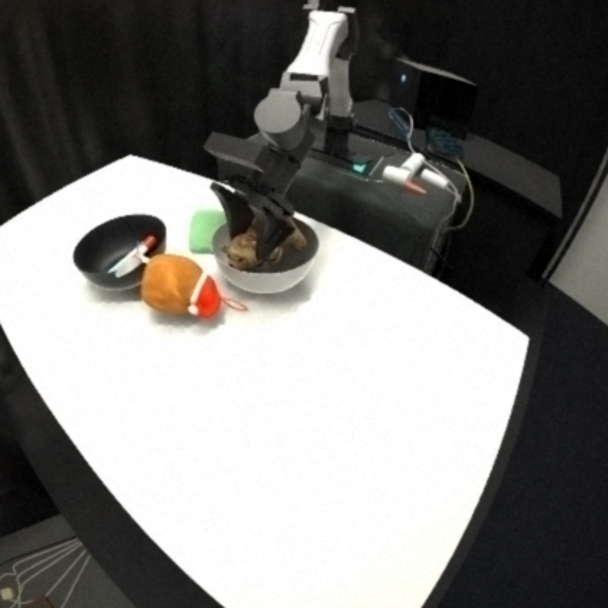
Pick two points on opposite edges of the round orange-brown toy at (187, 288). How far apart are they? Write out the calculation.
True span ~ 16.3 cm
Endpoints: (143, 274), (248, 308)
Span in the image = sqrt((248 - 143)**2 + (308 - 274)**2) = 110 px
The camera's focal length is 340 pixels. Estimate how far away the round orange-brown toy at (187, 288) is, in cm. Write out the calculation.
Depth = focal length * true span / span in the image = 340 * 16.3 / 110 = 50.4 cm
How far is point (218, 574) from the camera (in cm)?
30.3
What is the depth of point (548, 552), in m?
0.813
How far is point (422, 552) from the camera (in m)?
0.308
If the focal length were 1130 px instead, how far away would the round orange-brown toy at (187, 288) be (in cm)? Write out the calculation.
Depth = focal length * true span / span in the image = 1130 * 16.3 / 110 = 167.4 cm
